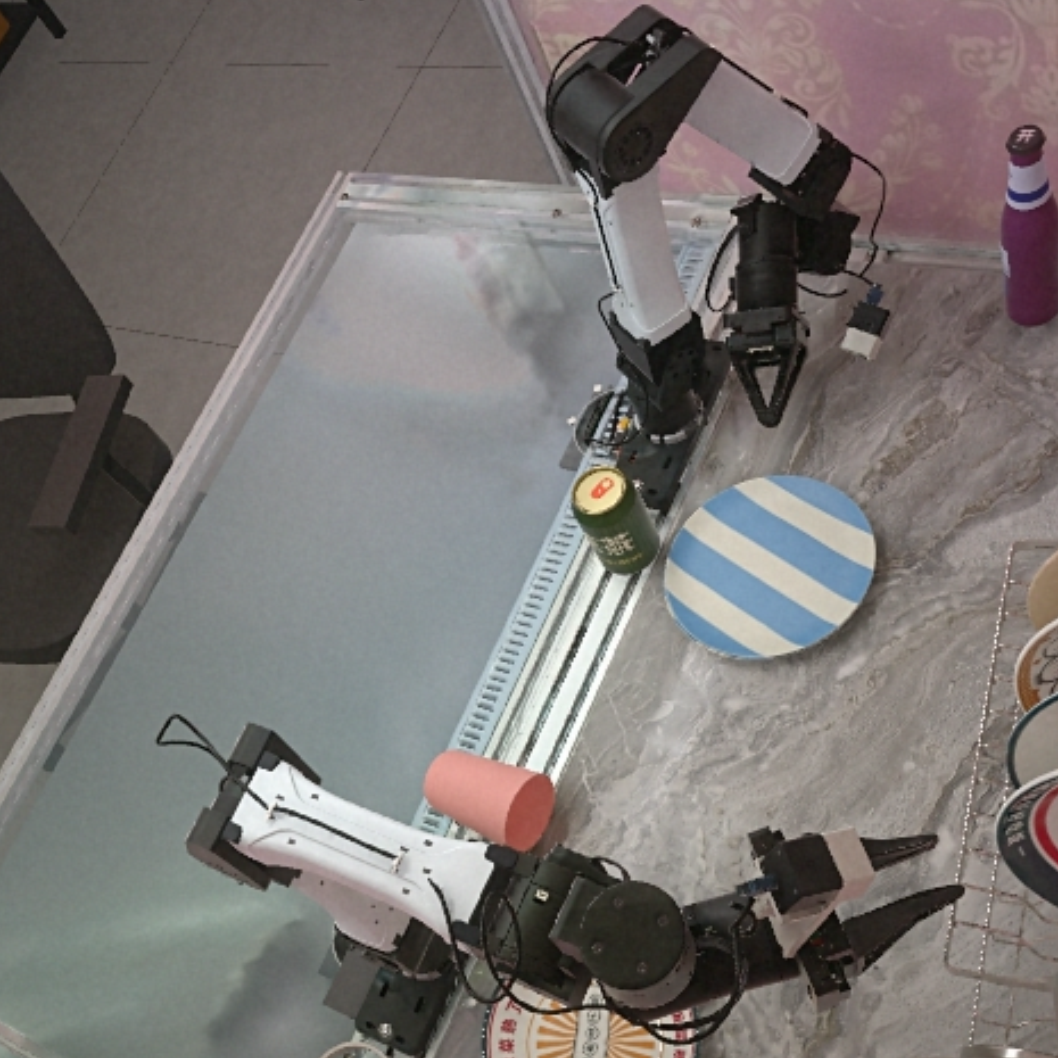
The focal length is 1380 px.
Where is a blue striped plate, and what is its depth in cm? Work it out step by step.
Position in the image: (745, 601)
Edges: (667, 566), (875, 566)
Span in pixels = 875 − 667 = 208 px
Physical span ≈ 20.2 cm
Distance from the camera = focal length × physical span ÷ span in pixels = 1380 × 20.2 ÷ 208 = 134.0 cm
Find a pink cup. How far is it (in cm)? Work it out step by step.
Position in the image: (458, 777)
Edges: (426, 780), (550, 817)
Span in pixels = √((550 − 426)² + (817 − 780)²) = 129 px
Physical span ≈ 12.6 cm
Distance from the camera = focal length × physical span ÷ span in pixels = 1380 × 12.6 ÷ 129 = 134.8 cm
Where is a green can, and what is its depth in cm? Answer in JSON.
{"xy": [617, 508], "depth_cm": 132.6}
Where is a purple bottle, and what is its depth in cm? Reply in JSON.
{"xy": [1034, 203], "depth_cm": 121.7}
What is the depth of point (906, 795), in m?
1.21
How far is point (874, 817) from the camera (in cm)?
121.4
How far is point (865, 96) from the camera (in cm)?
137.1
